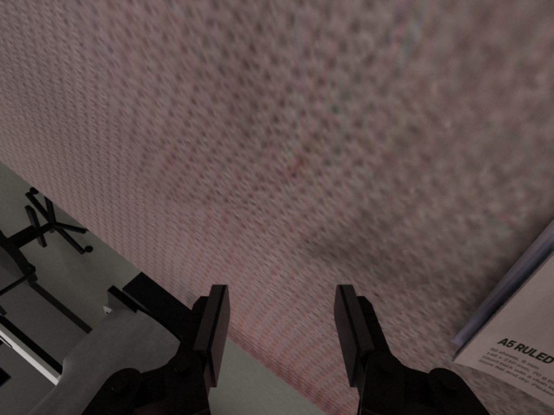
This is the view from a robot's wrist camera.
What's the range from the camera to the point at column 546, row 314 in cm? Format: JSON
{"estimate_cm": 12.0}
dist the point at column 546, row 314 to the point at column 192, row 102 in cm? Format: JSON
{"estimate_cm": 18.6}
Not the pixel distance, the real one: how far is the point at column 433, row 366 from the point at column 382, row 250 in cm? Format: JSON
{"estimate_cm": 9.0}
